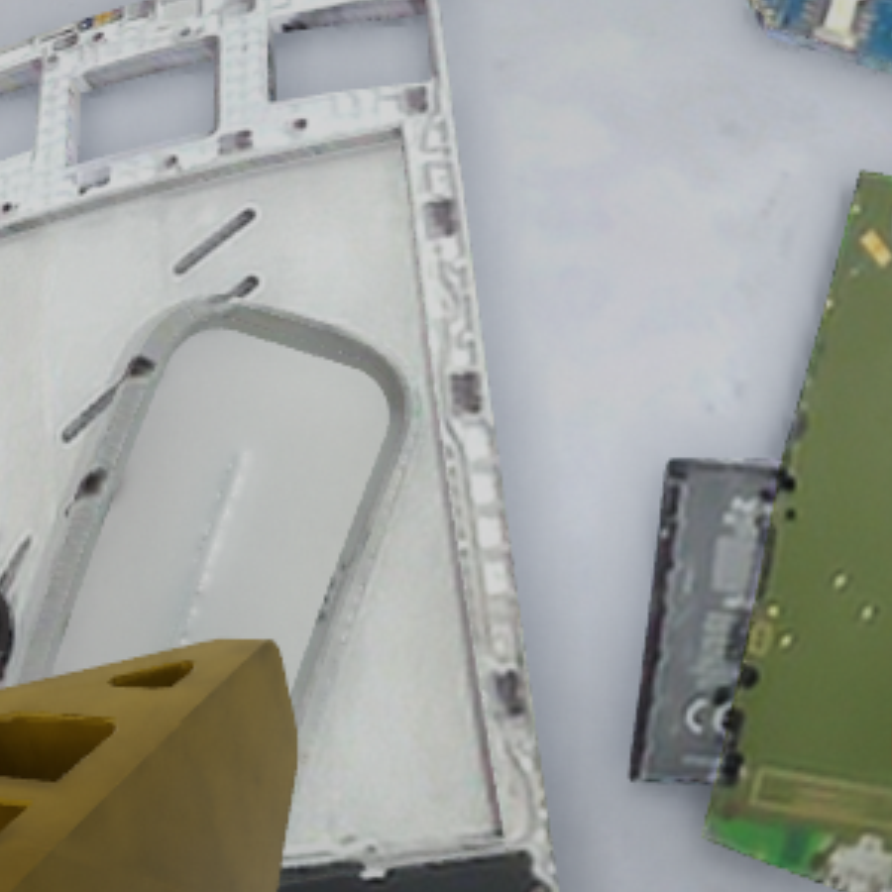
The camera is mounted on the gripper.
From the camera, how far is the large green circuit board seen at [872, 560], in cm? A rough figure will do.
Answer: 15 centimetres
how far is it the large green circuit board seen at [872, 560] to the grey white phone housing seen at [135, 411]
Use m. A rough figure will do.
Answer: 0.13 metres
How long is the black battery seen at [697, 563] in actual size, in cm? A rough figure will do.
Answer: 5 centimetres
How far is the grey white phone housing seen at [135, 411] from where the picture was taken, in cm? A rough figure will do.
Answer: 15 centimetres
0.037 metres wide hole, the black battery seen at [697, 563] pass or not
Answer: Yes
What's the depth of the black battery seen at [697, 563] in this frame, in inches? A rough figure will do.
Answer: 6 inches
